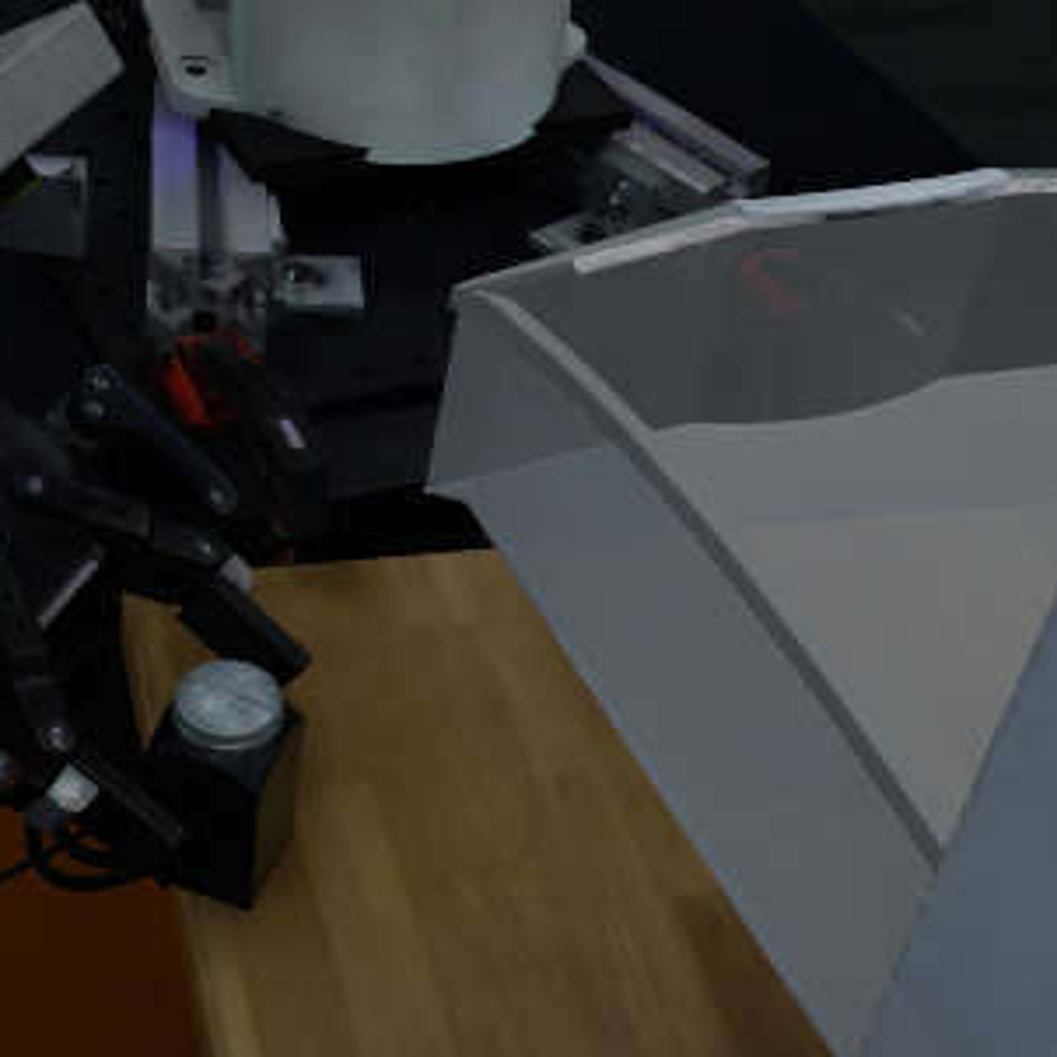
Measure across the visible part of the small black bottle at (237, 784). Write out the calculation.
True span ≈ 4.7 cm
Endpoints: (143, 775), (297, 791)
Span in pixels = √((297 − 143)² + (791 − 775)²) = 155 px
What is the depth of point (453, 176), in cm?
86.8
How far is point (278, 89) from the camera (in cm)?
76.8
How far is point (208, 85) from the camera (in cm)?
78.1
